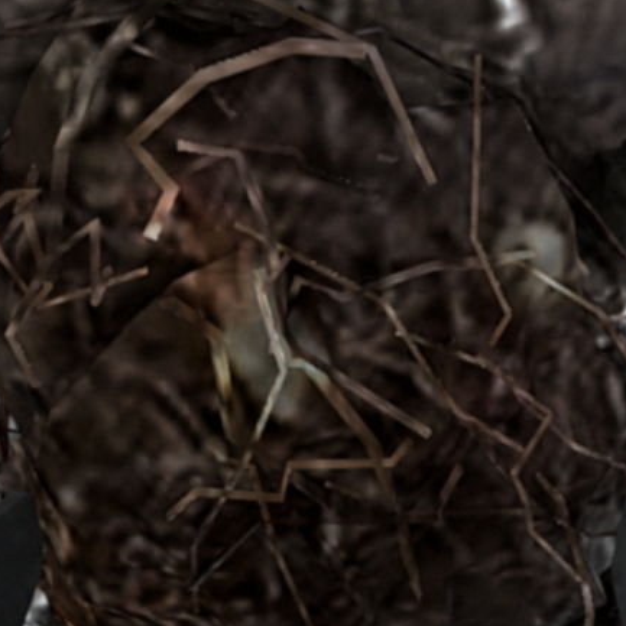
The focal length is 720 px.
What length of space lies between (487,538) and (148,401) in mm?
60

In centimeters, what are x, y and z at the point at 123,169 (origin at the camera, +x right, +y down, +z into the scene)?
(-2.6, -1.9, 9.6)

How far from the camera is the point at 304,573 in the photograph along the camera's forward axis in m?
0.12

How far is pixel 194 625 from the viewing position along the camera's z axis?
128mm

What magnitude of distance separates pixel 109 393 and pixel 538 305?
0.209 feet

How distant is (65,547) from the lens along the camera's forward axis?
12.4 centimetres

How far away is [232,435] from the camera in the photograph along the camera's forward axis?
4.03 inches

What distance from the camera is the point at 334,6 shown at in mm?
107

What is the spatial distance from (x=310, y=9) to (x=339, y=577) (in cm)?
8.8

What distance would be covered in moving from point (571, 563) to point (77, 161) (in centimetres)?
10.3

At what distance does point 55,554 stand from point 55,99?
75 millimetres

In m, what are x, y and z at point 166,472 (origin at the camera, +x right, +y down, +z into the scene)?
(-0.021, 0.023, 0.109)

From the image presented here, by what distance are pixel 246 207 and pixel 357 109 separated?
2.0cm

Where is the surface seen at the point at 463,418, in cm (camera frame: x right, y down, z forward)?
(2.1, 1.4, 10.0)

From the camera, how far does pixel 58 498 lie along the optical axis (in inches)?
4.56

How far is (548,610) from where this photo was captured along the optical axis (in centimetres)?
13.3

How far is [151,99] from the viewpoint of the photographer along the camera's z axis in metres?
0.09

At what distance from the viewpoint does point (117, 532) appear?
11.8 cm
